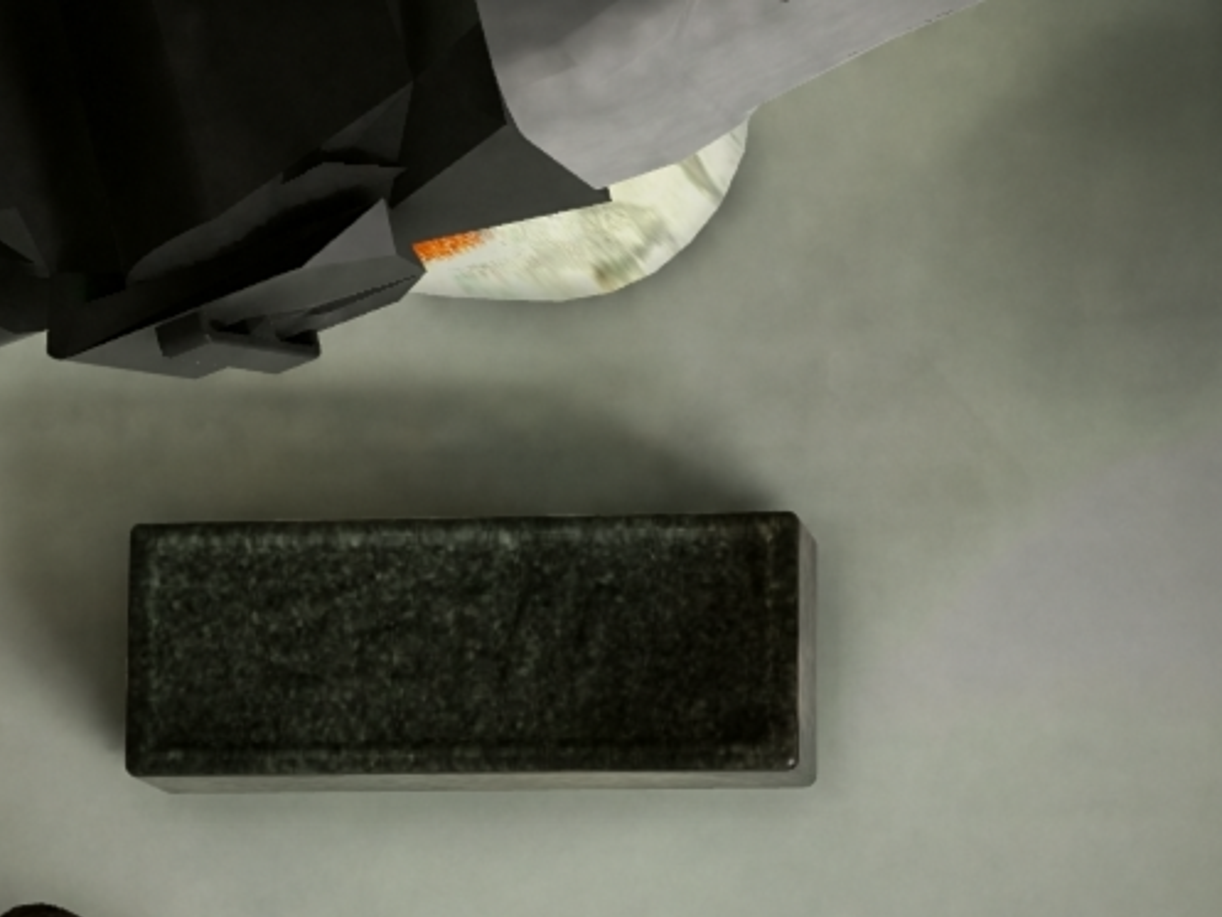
Can you estimate how long the black duster at (529, 682) is (cm)? 12.7cm.
If I'm looking through this camera, how far away is the black duster at (529, 682) (cm)? 103.3cm.
Judging by the image, how wide do you think the black duster at (529, 682) is (cm)? 5.2cm.
